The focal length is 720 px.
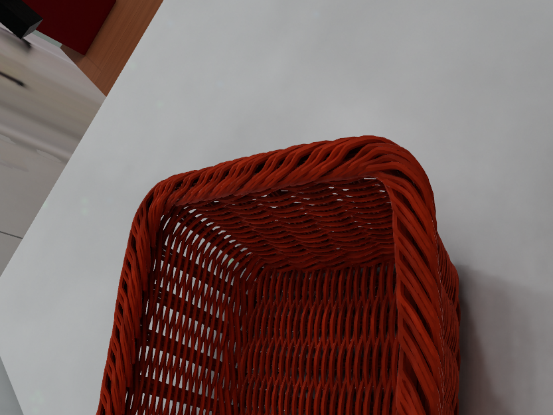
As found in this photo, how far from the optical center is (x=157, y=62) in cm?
61.5

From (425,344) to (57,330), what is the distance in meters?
0.404

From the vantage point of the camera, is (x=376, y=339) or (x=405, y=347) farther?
(x=376, y=339)

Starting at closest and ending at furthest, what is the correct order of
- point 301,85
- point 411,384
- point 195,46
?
point 411,384
point 301,85
point 195,46

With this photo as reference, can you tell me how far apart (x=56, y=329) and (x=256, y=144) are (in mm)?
244

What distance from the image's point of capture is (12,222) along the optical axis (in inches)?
36.81

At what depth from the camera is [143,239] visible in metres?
0.405

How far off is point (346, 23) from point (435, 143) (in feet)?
0.402

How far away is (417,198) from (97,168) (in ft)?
1.325

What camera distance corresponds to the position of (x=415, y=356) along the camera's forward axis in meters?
0.269

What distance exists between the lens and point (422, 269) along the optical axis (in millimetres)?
278

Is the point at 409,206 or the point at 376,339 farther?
the point at 376,339

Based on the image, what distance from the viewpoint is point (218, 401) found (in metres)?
0.420

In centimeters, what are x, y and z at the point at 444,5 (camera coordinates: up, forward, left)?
(11.8, 42.1, -9.8)

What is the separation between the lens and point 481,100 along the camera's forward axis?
1.256 ft

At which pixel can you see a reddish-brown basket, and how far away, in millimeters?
[417, 282], 277 millimeters

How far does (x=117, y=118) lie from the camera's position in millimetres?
631

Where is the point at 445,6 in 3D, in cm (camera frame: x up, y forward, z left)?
(11.7, 42.0, -9.8)
